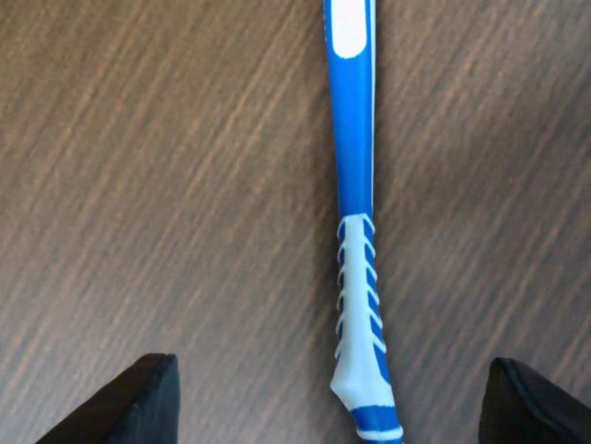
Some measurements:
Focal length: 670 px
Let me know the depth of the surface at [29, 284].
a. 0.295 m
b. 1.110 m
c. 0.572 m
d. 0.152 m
d.

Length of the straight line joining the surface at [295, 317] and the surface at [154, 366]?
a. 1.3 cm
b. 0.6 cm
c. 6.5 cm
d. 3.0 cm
c.

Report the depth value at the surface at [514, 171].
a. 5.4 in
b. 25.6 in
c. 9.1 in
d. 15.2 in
a.

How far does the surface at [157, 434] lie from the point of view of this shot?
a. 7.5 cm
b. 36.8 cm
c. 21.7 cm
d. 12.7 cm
a.

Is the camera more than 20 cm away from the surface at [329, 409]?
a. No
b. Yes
a.

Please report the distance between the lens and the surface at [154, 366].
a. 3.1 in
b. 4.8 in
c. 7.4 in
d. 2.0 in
a.

